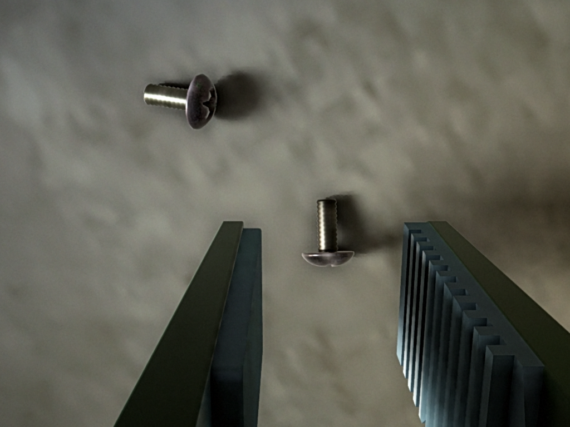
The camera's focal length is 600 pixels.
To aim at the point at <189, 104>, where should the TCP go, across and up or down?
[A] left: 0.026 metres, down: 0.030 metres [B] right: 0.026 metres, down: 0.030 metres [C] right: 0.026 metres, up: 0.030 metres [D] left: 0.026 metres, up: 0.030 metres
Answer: [D]
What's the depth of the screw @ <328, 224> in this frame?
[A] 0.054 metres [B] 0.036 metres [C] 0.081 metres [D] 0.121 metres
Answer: [D]
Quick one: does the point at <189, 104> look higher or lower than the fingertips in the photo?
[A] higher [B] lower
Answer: [A]
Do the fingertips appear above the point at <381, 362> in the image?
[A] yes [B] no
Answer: [A]
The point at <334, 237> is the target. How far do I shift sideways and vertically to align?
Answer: right: 0.002 metres, up: 0.003 metres
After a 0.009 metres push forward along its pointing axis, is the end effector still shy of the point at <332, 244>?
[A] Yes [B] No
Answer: [A]
